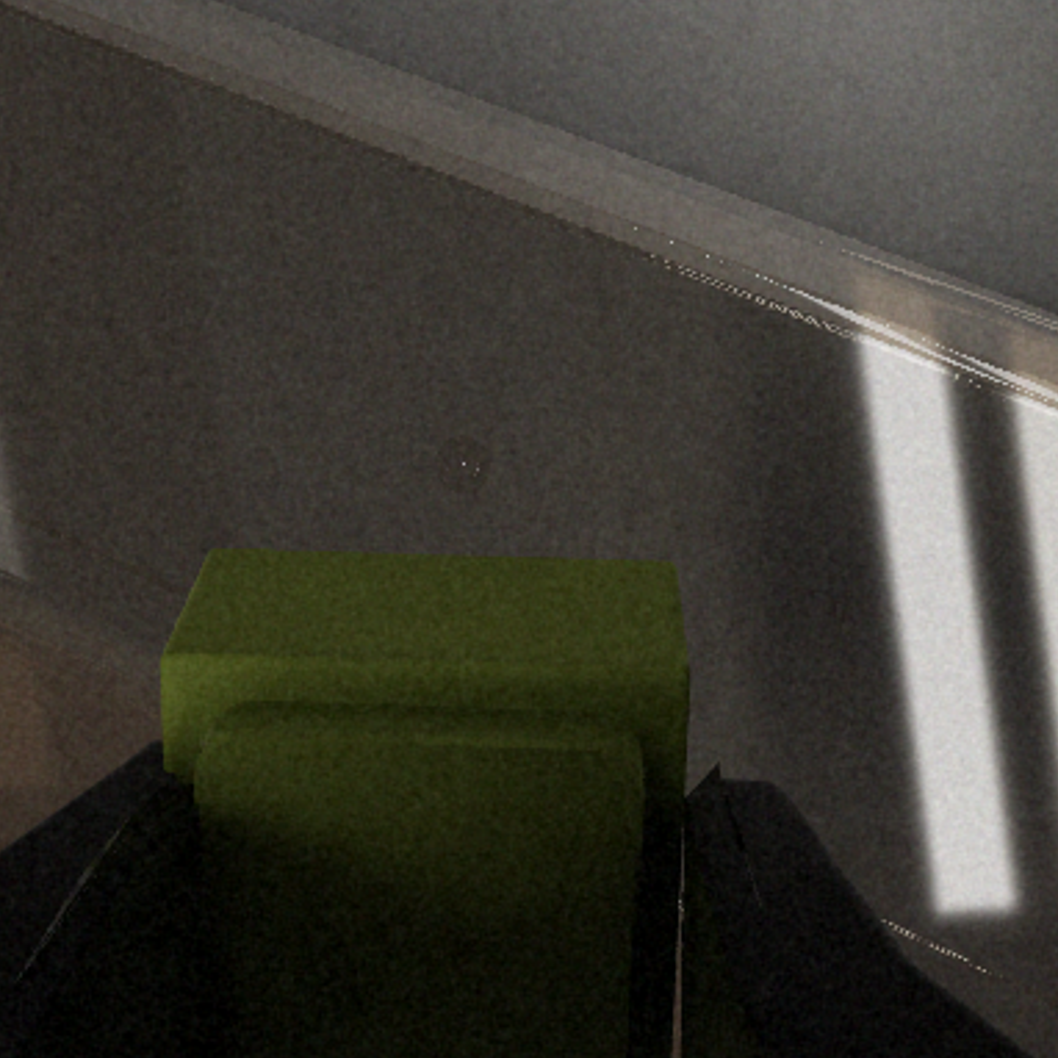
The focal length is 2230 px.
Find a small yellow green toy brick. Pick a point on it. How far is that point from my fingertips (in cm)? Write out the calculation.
Where the fingertips would meet: at (429, 756), depth ≈ 14.1 cm
Small yellow green toy brick: at (463, 857), depth ≈ 13.2 cm
Ahead = object depth − fingertip depth = 13.2 − 14.1 = -0.9 cm
Right of the fingertips ≈ 0.2 cm
Down from the fingertips ≈ 0.5 cm
Straight-line distance = √(ahead² + right² + down²) = √((-0.9)² + 0.2² + 0.5²) = 1.0 cm
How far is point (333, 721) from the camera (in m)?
0.131
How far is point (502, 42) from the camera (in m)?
0.252
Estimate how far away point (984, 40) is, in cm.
23.3
